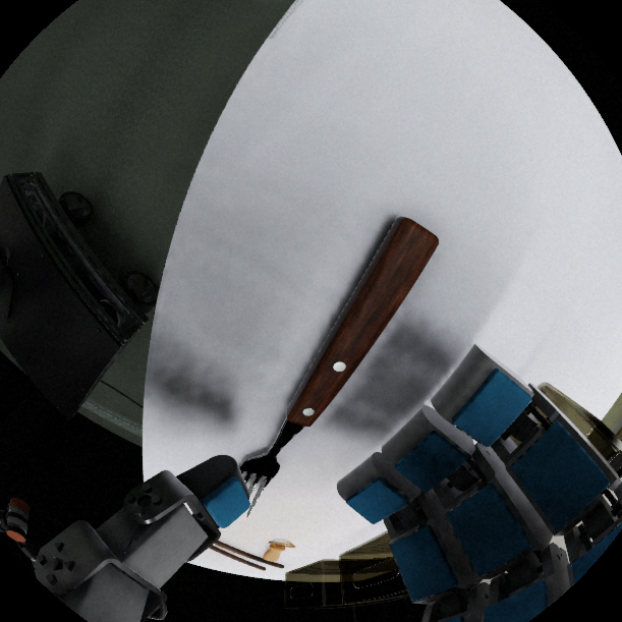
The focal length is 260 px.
Between the spot at column 491, row 230 and the spot at column 271, row 58, what's closest to the camera? That's the spot at column 271, row 58.
How far into the scene is the fork at column 408, row 259, counting from the camera? It's about 82 mm away.
The spot at column 509, row 466 is how far from the camera? Its depth is about 61 mm.
What is the depth value of the spot at column 243, row 209? About 83 mm from the camera.
Estimate the true distance between the fork at column 408, row 259 and the spot at column 509, row 466. Roughly 81 mm in a straight line.
